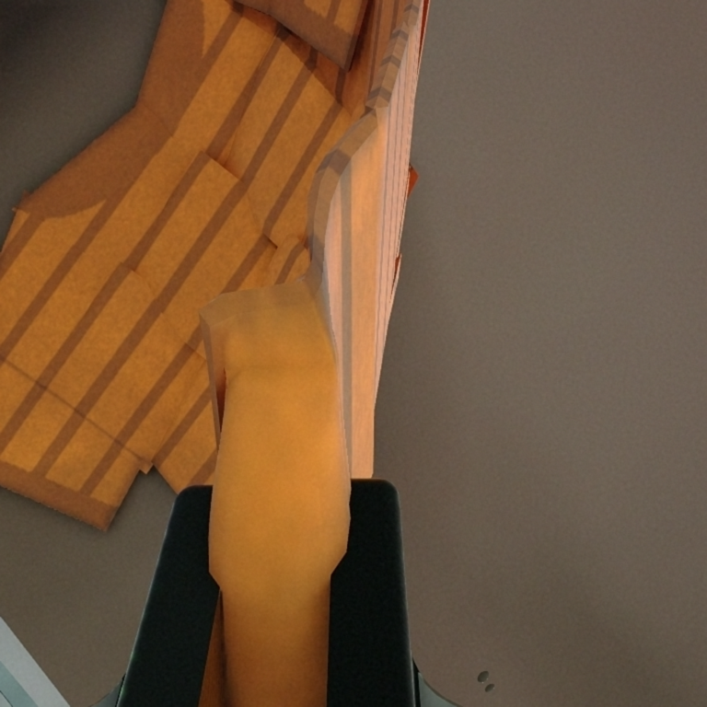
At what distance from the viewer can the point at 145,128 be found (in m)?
0.416

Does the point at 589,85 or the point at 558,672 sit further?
the point at 558,672

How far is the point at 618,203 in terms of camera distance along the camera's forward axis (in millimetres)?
433

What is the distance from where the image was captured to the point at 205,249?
41.7 cm

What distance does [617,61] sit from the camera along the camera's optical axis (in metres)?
0.424

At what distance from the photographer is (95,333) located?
430mm

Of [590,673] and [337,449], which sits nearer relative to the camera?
[337,449]

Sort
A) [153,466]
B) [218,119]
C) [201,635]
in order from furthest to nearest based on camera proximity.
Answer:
[153,466], [218,119], [201,635]

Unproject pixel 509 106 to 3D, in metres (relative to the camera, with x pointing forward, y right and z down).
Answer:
(0.426, 0.082, -0.129)

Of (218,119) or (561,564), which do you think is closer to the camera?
(218,119)

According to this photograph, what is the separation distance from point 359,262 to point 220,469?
67 mm

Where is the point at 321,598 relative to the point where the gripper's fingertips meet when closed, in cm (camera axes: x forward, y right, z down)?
(-1.9, 0.4, -0.1)

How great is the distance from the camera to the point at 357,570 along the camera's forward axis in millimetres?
68

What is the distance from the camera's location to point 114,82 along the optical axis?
0.421 meters

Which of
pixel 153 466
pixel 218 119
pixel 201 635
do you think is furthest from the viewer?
pixel 153 466

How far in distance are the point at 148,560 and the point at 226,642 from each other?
1.342 ft

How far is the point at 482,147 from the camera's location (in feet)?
1.405

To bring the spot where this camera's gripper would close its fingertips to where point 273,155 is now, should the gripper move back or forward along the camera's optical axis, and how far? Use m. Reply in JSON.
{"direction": "forward", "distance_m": 0.315}

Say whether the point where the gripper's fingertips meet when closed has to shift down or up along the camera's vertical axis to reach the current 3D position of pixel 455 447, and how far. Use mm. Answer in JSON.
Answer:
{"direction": "down", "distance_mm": 31}

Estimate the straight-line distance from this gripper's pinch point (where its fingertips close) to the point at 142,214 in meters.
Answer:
0.364

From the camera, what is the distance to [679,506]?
1.489 feet

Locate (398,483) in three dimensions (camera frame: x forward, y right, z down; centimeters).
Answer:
(45.0, 2.5, 7.2)

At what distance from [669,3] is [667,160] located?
8.0cm

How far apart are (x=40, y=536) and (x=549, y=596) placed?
28.6 centimetres

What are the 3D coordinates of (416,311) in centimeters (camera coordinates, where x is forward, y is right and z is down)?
(43.8, 3.4, -2.3)

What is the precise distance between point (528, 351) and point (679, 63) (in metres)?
0.169

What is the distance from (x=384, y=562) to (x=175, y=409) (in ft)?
1.237
